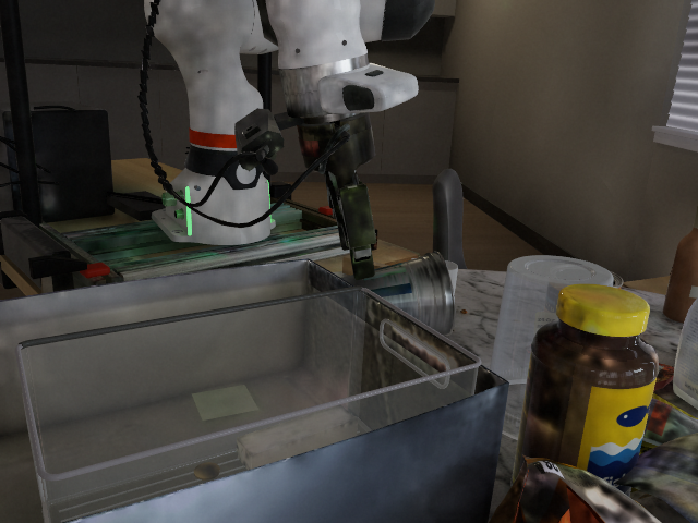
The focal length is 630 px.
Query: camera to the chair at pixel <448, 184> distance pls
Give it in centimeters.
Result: 147.1 centimeters
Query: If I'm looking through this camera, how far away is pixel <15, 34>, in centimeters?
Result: 94.2 centimeters
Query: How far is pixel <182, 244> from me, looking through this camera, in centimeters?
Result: 108.1 centimeters
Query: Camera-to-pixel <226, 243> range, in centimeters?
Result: 95.8 centimeters
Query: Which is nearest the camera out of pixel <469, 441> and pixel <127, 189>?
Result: Pixel <469, 441>
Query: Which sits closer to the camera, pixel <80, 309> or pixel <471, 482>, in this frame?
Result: Pixel <471, 482>
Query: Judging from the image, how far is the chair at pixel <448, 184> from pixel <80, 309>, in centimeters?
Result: 108.9 centimeters
